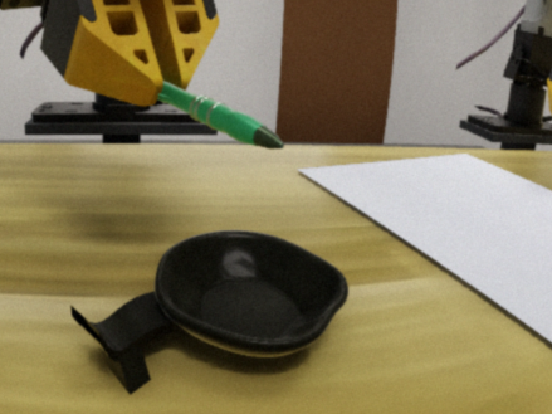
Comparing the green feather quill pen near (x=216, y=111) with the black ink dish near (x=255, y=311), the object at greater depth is the black ink dish.
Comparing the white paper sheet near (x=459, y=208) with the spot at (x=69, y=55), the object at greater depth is the white paper sheet near (x=459, y=208).
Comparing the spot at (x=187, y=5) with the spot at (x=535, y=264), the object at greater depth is the spot at (x=535, y=264).
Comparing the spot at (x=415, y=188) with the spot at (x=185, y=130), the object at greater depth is the spot at (x=185, y=130).
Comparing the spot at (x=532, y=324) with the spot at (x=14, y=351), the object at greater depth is the spot at (x=532, y=324).
